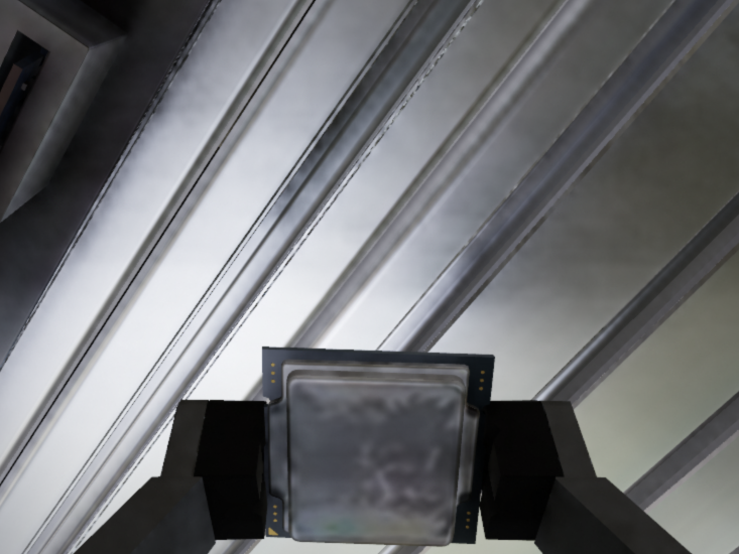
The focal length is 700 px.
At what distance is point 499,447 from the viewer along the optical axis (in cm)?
11.0

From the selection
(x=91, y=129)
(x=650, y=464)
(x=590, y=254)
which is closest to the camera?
(x=91, y=129)

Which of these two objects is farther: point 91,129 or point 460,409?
point 91,129

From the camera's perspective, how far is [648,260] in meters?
0.159

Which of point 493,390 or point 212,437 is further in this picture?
point 493,390

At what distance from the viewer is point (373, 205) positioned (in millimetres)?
152

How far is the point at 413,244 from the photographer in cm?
15.5

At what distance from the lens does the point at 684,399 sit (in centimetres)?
17.5

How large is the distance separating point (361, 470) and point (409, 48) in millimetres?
88

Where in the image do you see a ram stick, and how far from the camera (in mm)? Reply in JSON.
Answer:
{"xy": [16, 90], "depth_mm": 105}

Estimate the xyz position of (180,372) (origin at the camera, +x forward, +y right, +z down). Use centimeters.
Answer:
(18.0, -4.9, 2.5)

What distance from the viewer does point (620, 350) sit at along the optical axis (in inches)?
6.77

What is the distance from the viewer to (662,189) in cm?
15.3

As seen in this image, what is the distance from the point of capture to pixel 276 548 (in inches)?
7.47

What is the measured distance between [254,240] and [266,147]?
0.029 metres

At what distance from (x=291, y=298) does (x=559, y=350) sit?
6.4 centimetres

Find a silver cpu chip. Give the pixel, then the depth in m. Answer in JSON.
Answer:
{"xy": [412, 412], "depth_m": 0.112}

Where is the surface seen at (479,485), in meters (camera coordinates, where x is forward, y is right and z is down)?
(0.121, 0.019, 0.036)

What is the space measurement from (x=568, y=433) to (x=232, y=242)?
8.1 cm
